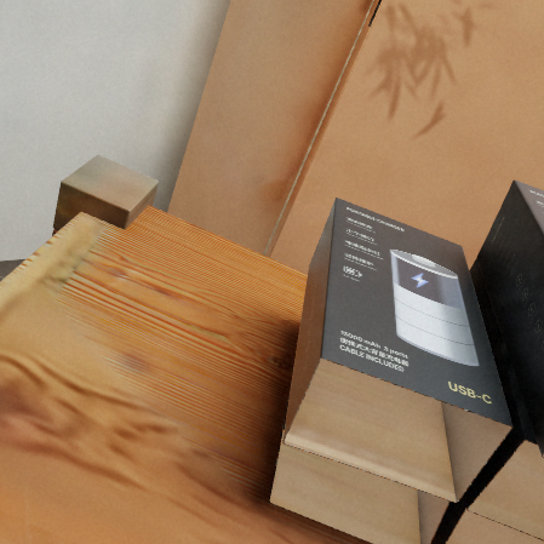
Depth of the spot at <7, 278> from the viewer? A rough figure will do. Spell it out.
Forty-three centimetres
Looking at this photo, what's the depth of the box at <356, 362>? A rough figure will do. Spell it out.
Twenty-nine centimetres
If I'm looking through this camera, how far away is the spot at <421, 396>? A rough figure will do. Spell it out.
Thirty-eight centimetres
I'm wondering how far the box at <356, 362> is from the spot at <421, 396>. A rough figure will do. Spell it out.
Twelve centimetres
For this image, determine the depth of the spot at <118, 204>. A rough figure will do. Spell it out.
Fifty-two centimetres
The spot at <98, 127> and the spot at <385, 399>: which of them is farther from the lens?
The spot at <98, 127>
